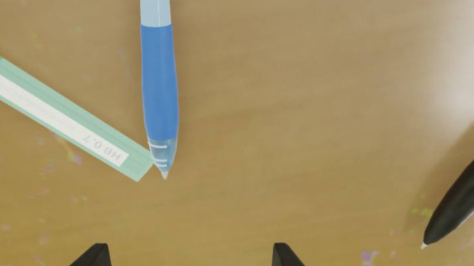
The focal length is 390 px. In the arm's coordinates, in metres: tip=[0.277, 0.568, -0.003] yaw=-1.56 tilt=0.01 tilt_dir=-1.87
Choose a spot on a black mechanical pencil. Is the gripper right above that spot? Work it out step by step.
Black mechanical pencil: at (446, 217)
Spot straight below the gripper: (198, 151)
Gap right in the picture: about 0.094 m
Gap up in the picture: about -0.023 m
Picture right, in the arm's axes = (cos(yaw), sin(yaw)) = (cos(-1.56), sin(-1.56)) = (0.011, -1.000)
Picture up, in the arm's axes = (-sin(yaw), cos(yaw)) = (1.000, 0.011)
Move = gap right * picture right + gap up * picture up = 0.094 * (0.011, -1.000) + (-0.023) * (1.000, 0.011) = (-0.022, -0.094) m
New position = tip + move = (0.277, 0.568) + (-0.022, -0.094) = (0.255, 0.474) m
Length of the move = sqrt((-0.022)^2 + (-0.094)^2) = 0.097 m
Lined up (within 0.02 m)? 0.097 >= 0.02, so no
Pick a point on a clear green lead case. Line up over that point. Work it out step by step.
Clear green lead case: at (78, 133)
Spot straight below the gripper: (198, 151)
Gap right in the picture: about -0.040 m
Gap up in the picture: about 0.011 m
Picture right, in the arm's axes = (cos(yaw), sin(yaw)) = (cos(-1.56), sin(-1.56)) = (0.011, -1.000)
Picture up, in the arm's axes = (-sin(yaw), cos(yaw)) = (1.000, 0.011)
Move = gap right * picture right + gap up * picture up = -0.040 * (0.011, -1.000) + 0.011 * (1.000, 0.011) = (0.011, 0.040) m
New position = tip + move = (0.277, 0.568) + (0.011, 0.040) = (0.288, 0.608) m
Length of the move = sqrt(0.011^2 + 0.040^2) = 0.041 m
Lined up already (within 0.02 m)? 0.041 >= 0.02, so no
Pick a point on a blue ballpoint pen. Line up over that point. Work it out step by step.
Blue ballpoint pen: at (159, 43)
Spot straight below the gripper: (198, 151)
Gap right in the picture: about -0.010 m
Gap up in the picture: about 0.043 m
Picture right, in the arm's axes = (cos(yaw), sin(yaw)) = (cos(-1.56), sin(-1.56)) = (0.011, -1.000)
Picture up, in the arm's axes = (-sin(yaw), cos(yaw)) = (1.000, 0.011)
Move = gap right * picture right + gap up * picture up = -0.010 * (0.011, -1.000) + 0.043 * (1.000, 0.011) = (0.043, 0.010) m
New position = tip + move = (0.277, 0.568) + (0.043, 0.010) = (0.320, 0.578) m
Length of the move = sqrt(0.043^2 + 0.010^2) = 0.044 m
Lined up already (within 0.02 m)? 0.044 >= 0.02, so no
